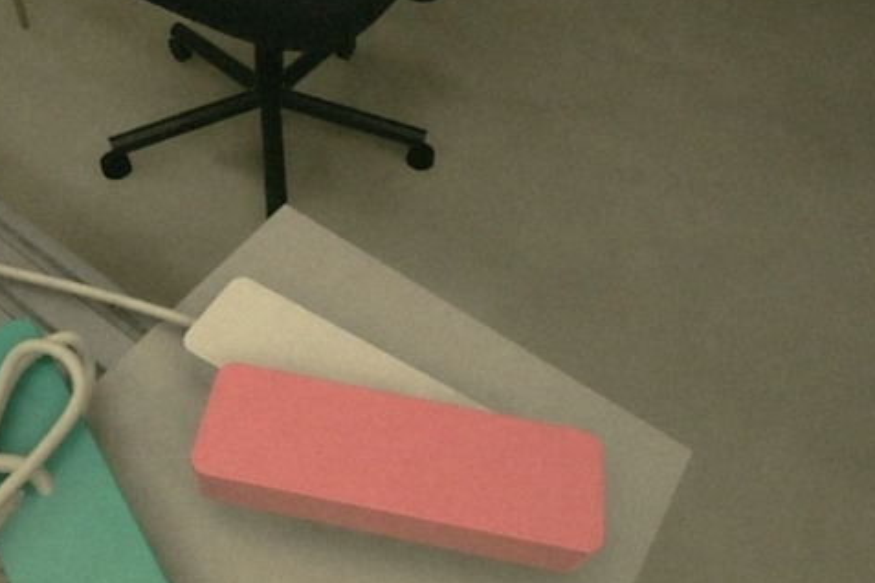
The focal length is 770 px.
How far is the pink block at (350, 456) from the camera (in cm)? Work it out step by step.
Physical size ≈ 16.2 cm
Edge pixels: (200, 426), (603, 507)
Size in the image = √((603 − 200)² + (507 − 426)²) = 411 px
Distance = focal length × physical size ÷ size in the image = 770 × 16.2 ÷ 411 = 30.4 cm
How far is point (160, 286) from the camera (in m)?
1.324
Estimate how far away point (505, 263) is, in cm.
141.7
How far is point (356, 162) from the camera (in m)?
1.543
